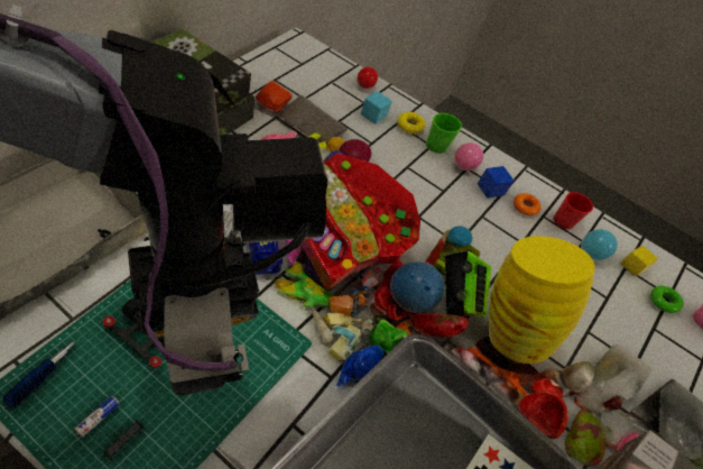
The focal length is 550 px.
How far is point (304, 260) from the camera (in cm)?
72.9
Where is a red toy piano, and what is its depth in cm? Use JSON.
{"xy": [384, 209], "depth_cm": 70.5}
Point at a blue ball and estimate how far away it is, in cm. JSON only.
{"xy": [417, 286], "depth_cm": 64.9}
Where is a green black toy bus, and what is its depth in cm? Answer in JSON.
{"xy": [471, 297], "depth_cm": 67.2}
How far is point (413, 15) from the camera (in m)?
1.53
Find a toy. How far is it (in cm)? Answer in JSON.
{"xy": [373, 111], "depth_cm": 89.8}
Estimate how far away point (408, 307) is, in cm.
66.7
